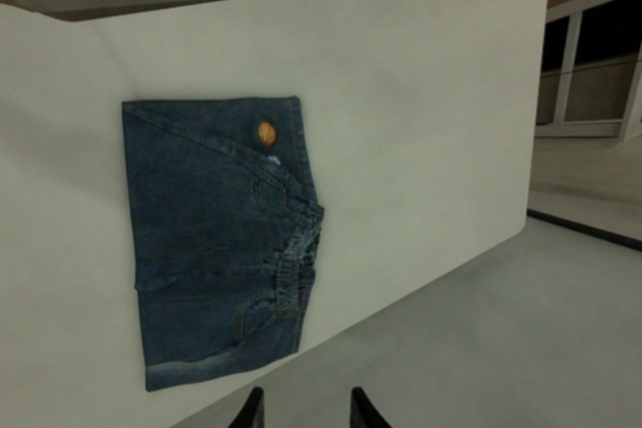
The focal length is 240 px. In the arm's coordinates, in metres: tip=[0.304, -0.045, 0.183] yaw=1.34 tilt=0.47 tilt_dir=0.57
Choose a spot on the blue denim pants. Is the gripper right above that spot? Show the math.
Blue denim pants: at (246, 166)
Spot straight below the gripper: (248, 241)
Gap right in the image ≈ 0.005 m
Gap up in the image ≈ 0.105 m
Image right, in the arm's axes = (cos(yaw), sin(yaw)) = (cos(1.34), sin(1.34)) = (0.229, 0.973)
Image up, in the arm's axes = (-sin(yaw), cos(yaw)) = (-0.973, 0.229)
Move = gap right × image right + gap up × image up = 0.005 × (0.229, 0.973) + 0.105 × (-0.973, 0.229) = (-0.101, 0.029) m
Target = tip + move = (0.304, -0.045) + (-0.101, 0.029) = (0.203, -0.016) m
Distance to move = √((-0.101)² + 0.029²) = 0.105 m
Lined up (within 0.02 m)? 0.105 ≥ 0.02, so no
